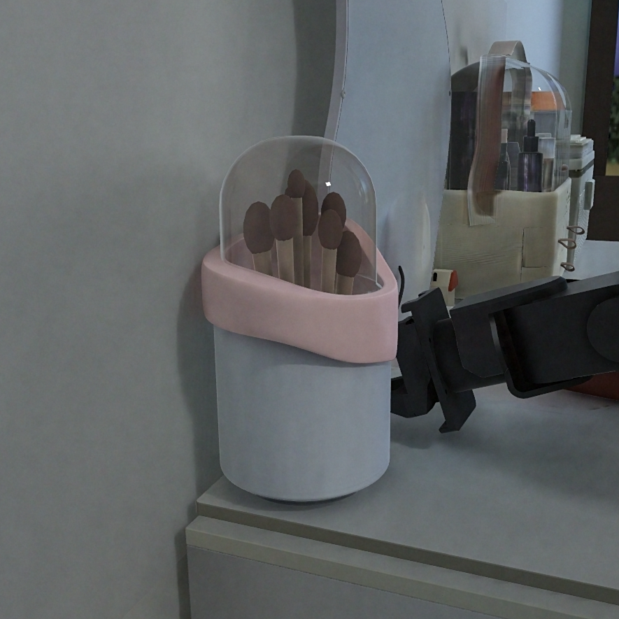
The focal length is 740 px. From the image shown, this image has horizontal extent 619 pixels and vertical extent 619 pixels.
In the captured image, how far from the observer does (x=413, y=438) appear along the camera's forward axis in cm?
58.2

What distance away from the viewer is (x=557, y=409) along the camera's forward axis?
24.97 inches

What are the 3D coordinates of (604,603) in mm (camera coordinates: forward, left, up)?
(399, -161, -160)

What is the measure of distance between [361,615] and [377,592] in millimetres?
21

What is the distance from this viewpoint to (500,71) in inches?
35.58

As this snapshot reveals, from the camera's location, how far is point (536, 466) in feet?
1.75

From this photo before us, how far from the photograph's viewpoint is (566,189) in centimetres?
103.4

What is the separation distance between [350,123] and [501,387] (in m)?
0.28

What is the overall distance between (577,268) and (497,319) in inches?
29.50

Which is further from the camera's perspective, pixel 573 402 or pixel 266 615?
pixel 573 402

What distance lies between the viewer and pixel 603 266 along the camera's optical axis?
47.75 inches

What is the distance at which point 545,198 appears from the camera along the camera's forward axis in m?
0.93

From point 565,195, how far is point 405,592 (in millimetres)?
752

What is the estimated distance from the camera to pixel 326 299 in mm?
429

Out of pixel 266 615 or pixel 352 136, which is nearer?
pixel 266 615

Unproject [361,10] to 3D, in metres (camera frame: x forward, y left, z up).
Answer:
(0.591, -0.042, 0.242)

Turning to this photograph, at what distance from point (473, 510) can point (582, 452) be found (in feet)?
0.42

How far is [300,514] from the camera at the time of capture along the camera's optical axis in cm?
47.6

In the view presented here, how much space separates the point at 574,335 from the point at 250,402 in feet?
0.72

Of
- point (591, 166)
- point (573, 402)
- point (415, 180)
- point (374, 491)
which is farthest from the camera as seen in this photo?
point (591, 166)

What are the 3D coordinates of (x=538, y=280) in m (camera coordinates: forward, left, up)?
(0.533, -0.167, 0.021)

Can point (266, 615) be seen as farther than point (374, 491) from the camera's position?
No

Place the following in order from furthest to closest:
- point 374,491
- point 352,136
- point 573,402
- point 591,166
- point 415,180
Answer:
point 591,166 → point 415,180 → point 573,402 → point 352,136 → point 374,491
